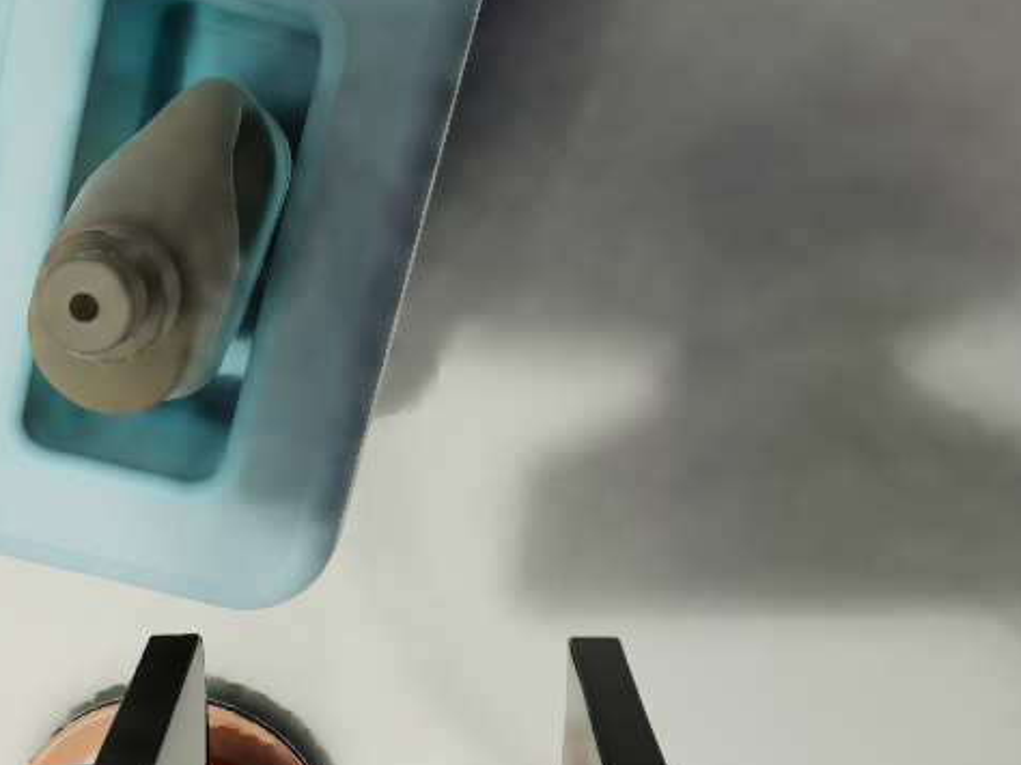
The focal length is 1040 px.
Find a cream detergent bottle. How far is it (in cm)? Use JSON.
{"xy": [143, 220], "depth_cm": 15.6}
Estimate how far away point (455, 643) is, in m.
0.318
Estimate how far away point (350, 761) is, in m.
0.326
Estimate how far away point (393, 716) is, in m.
0.323
